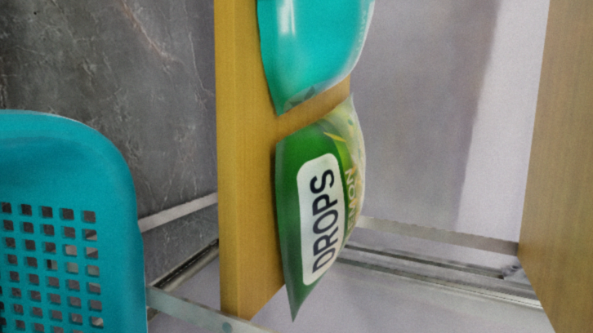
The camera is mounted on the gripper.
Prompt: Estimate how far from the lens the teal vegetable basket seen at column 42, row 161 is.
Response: ~161mm

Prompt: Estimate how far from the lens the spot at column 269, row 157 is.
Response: ~192mm

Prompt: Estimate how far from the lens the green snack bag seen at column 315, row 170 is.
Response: ~205mm

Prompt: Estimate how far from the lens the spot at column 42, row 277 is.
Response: ~187mm

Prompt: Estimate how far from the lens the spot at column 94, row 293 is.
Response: ~183mm

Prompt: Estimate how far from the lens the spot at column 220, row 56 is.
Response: ~157mm

